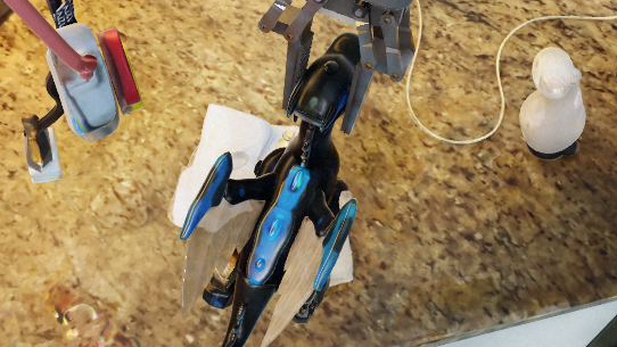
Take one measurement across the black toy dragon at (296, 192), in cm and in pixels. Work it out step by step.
Actual span ≈ 10.9 cm
Endpoints: (214, 162), (355, 214)
Span in the image = √((355 − 214)² + (214 − 162)²) = 150 px
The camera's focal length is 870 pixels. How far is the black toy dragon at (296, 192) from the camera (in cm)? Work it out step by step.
Distance from the camera = focal length × actual span / span in the image = 870 × 10.9 / 150 = 63.2 cm
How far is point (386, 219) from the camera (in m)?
0.839
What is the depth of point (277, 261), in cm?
65.4
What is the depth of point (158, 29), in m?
0.939
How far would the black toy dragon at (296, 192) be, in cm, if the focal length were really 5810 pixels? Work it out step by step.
Distance from the camera = focal length × actual span / span in the image = 5810 × 10.9 / 150 = 422.2 cm
